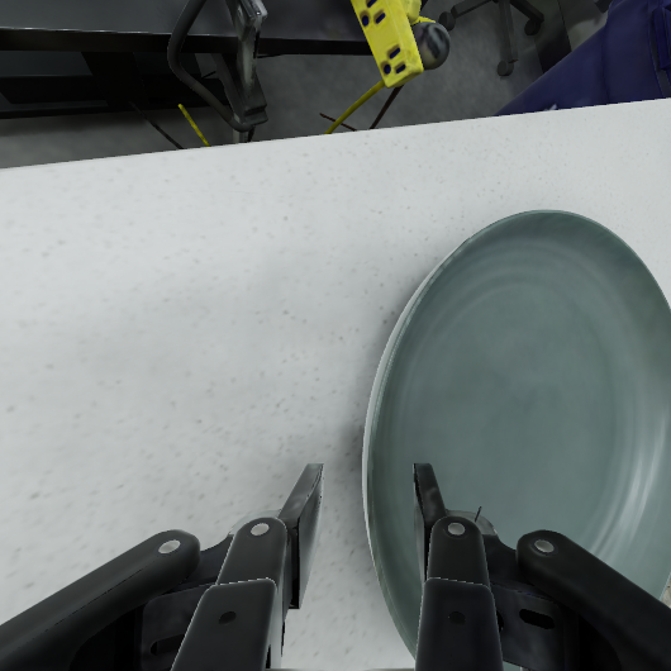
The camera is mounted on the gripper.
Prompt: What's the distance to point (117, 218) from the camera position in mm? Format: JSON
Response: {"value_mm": 142}

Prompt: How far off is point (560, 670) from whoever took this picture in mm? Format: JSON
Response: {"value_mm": 73}

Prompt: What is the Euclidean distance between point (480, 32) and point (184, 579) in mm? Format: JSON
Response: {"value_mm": 1835}

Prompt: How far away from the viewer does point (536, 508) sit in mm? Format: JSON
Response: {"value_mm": 212}

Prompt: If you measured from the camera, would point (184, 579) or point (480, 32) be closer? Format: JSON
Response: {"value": "point (184, 579)"}

